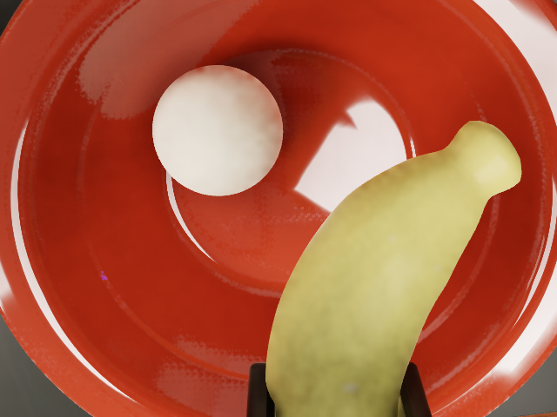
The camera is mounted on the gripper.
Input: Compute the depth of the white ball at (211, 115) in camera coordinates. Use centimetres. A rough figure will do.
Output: 17 cm
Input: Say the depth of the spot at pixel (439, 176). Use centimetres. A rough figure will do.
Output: 12 cm
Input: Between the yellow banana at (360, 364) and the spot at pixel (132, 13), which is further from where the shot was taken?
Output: The spot at pixel (132, 13)
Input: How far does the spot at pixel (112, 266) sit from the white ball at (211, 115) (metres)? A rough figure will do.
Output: 0.06 m
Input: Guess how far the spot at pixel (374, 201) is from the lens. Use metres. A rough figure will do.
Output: 0.12 m
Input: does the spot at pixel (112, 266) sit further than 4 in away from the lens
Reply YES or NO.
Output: YES
